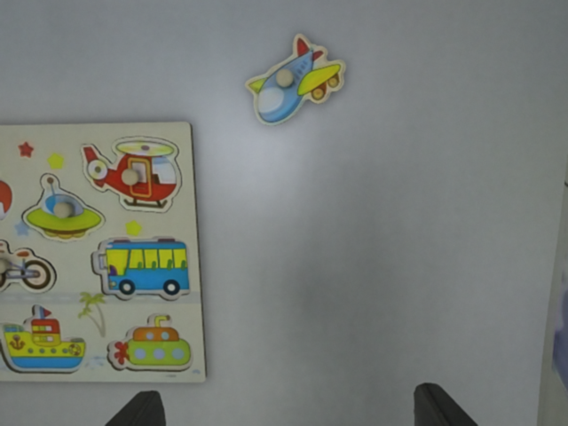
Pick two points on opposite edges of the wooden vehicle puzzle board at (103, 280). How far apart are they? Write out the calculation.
True span ≈ 22.3 cm
Endpoints: (103, 123), (103, 381)
Apparent span = 381 − 123 = 258 px
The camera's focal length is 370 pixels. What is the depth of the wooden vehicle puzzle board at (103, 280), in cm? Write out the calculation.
Distance from the camera = focal length × true span ÷ apparent span = 370 × 22.3 ÷ 258 = 32.0 cm
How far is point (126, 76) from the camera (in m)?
0.29
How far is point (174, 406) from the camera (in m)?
0.34
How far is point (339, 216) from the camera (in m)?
0.30
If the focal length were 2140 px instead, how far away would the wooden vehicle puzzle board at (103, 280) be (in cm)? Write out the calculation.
Distance from the camera = focal length × true span ÷ apparent span = 2140 × 22.3 ÷ 258 = 185.0 cm
